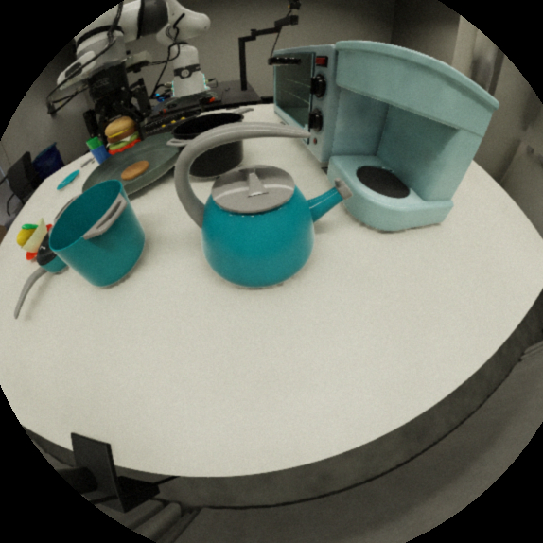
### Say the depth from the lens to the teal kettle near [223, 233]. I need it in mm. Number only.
161

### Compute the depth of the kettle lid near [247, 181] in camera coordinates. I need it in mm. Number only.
163

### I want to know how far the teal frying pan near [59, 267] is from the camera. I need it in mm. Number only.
206

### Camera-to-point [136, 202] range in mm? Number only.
292

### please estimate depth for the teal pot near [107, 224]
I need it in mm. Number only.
143

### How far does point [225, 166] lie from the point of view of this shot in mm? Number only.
291

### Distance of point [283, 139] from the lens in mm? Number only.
398

